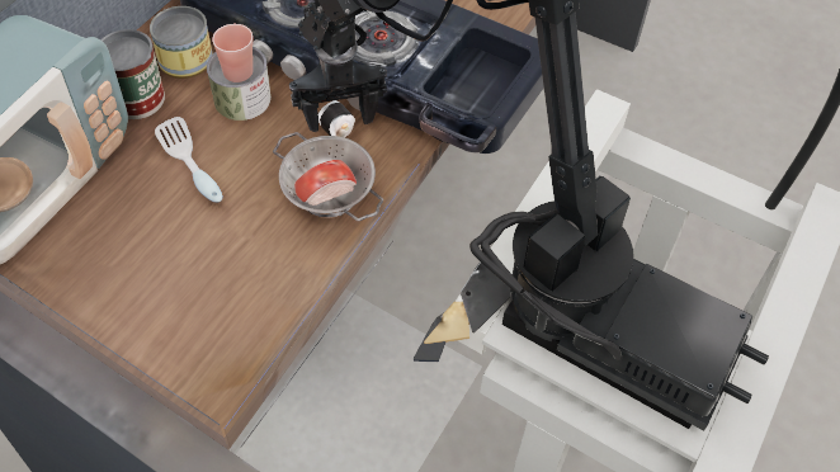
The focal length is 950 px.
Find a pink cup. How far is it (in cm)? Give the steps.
Position in the image: (236, 37)
Endpoints: (232, 24), (232, 82)
Apparent size = 82 - 24 = 58 px
True size ~ 6.2 cm
Distance from the camera = focal length * true size / apparent size = 950 * 6.2 / 58 = 101.6 cm
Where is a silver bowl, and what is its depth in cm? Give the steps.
Position in the image: (336, 204)
Endpoints: (279, 172), (374, 179)
Apparent size = sqrt((374 - 279)**2 + (179 - 172)**2) = 95 px
True size ~ 9.6 cm
Distance from the camera = focal length * true size / apparent size = 950 * 9.6 / 95 = 96.0 cm
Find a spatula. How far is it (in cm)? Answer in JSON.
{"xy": [185, 154], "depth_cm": 101.2}
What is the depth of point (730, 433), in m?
0.791
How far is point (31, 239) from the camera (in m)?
0.948
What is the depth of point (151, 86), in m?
1.028
